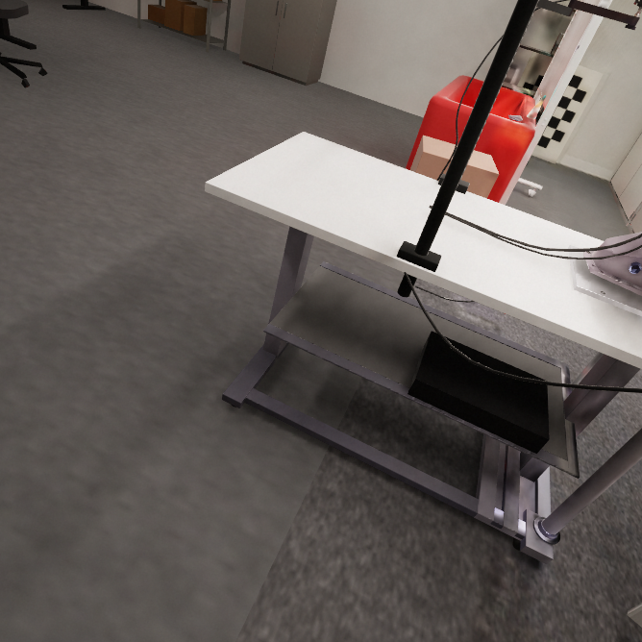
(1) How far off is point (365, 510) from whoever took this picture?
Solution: 4.5 feet
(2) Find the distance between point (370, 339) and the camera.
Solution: 4.7 feet
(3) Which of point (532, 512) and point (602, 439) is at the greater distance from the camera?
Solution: Point (602, 439)
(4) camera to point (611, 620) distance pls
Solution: 4.2 feet
